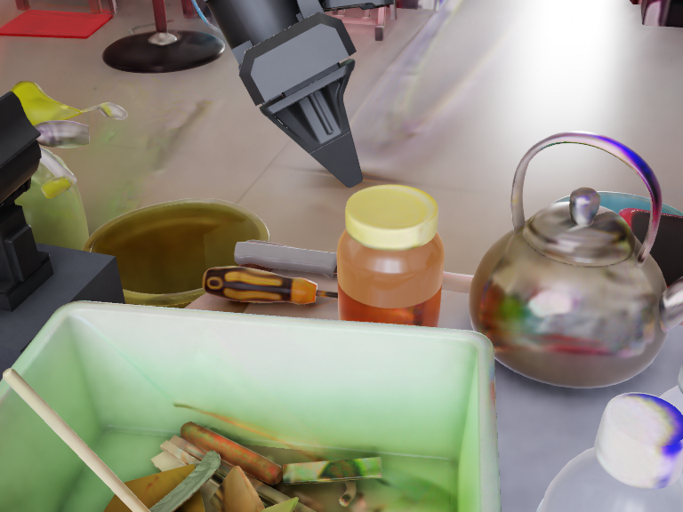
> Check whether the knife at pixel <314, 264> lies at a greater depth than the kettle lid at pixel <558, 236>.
yes
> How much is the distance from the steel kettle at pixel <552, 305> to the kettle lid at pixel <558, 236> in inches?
around 2.2 inches
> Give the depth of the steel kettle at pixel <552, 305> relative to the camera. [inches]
around 23.4 inches
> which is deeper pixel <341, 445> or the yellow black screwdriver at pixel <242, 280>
the yellow black screwdriver at pixel <242, 280>
